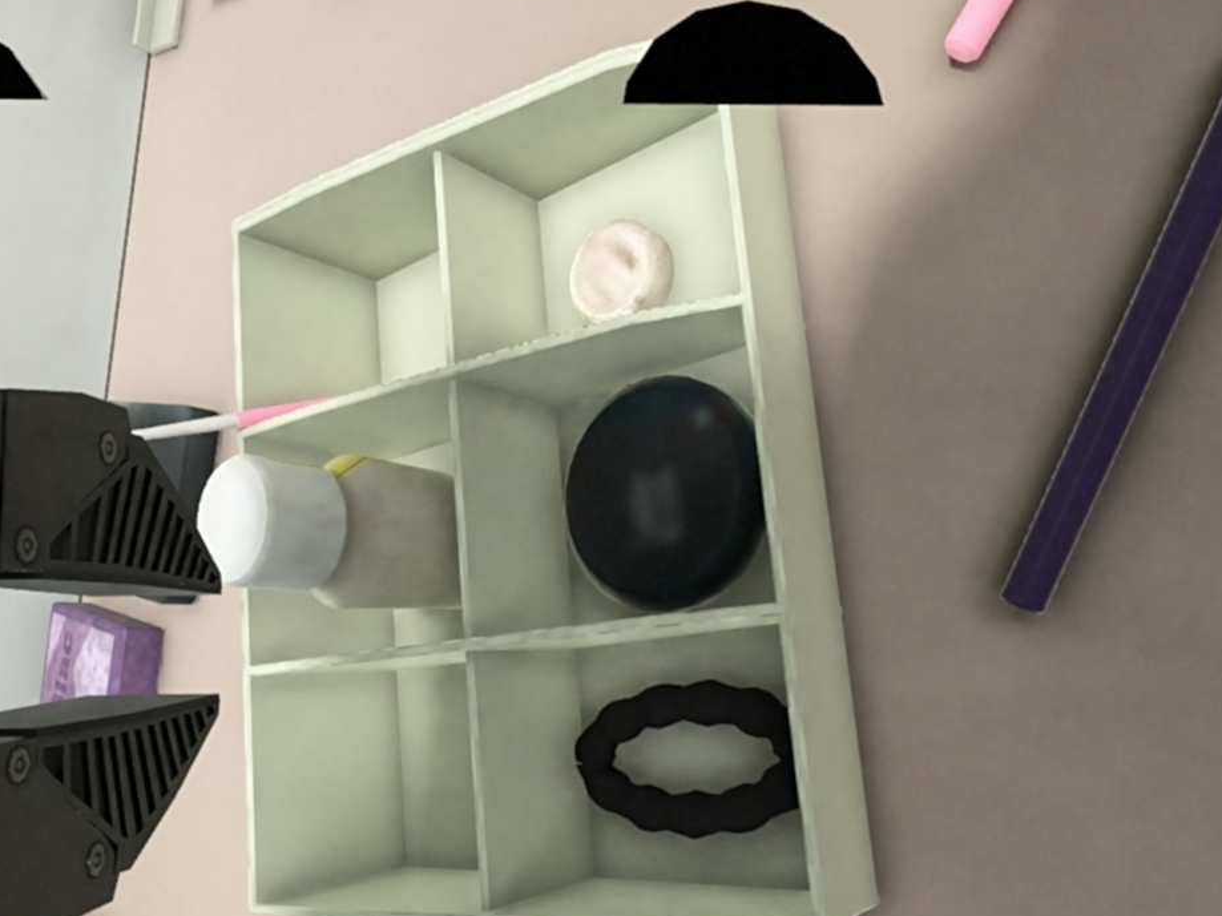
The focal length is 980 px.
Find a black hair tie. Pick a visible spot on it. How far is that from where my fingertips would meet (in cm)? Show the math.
Where the fingertips would meet: pixel (153, 644), depth ≈ 19.9 cm
Black hair tie: pixel (630, 722), depth ≈ 26.9 cm
Ahead = object depth - fingertip depth = 26.9 - 19.9 = 7.0 cm
Right of the fingertips ≈ 10.2 cm
Down from the fingertips ≈ 2.9 cm
Straight-line distance = √(ahead² + right² + down²) = √(7.0² + 10.2² + 2.9²) = 12.7 cm
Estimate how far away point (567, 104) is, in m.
0.270
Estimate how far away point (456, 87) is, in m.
0.357
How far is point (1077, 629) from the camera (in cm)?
21.4
